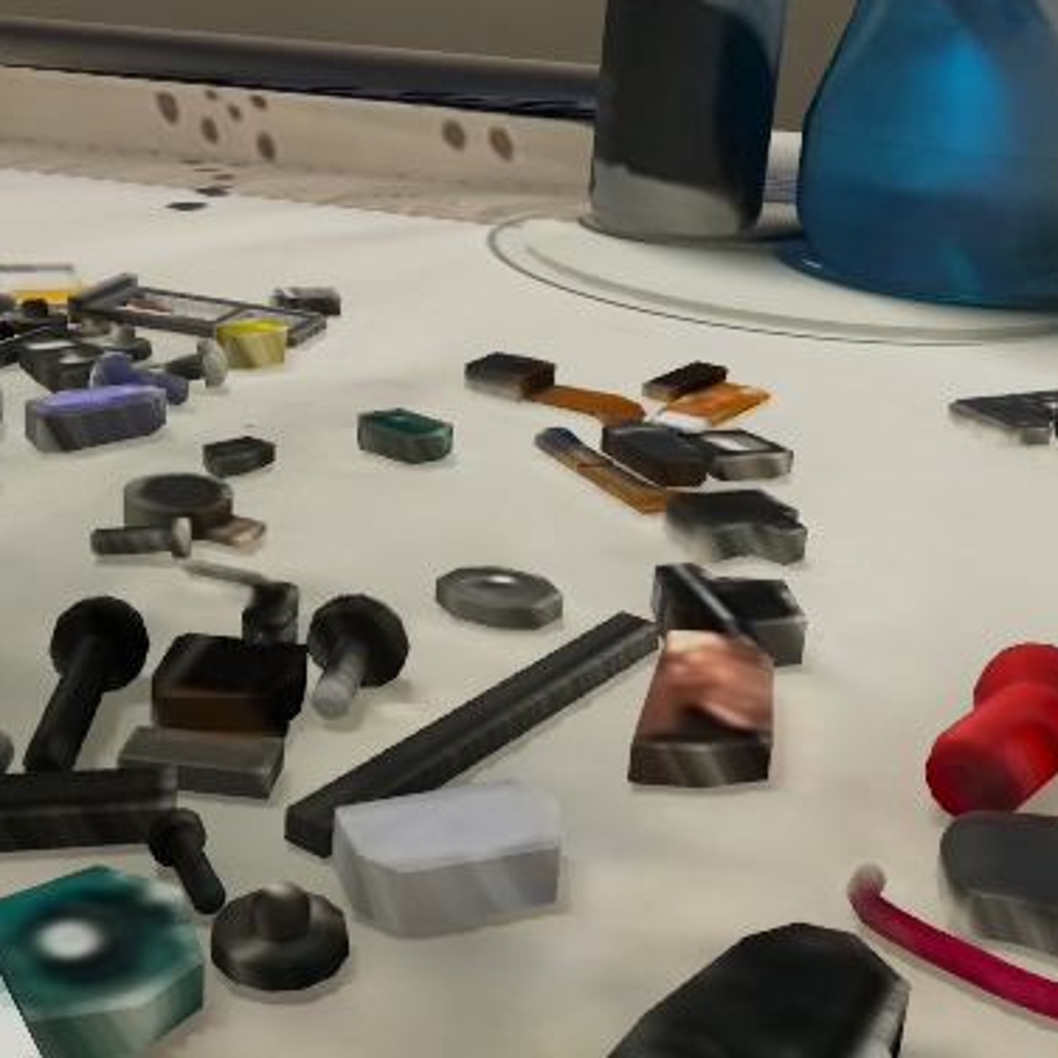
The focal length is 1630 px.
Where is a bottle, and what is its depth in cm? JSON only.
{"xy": [679, 66], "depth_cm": 28.8}
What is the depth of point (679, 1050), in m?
0.080
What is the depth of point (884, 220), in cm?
27.0
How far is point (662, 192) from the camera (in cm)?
29.4
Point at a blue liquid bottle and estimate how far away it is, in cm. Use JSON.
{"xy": [1000, 37], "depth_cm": 26.1}
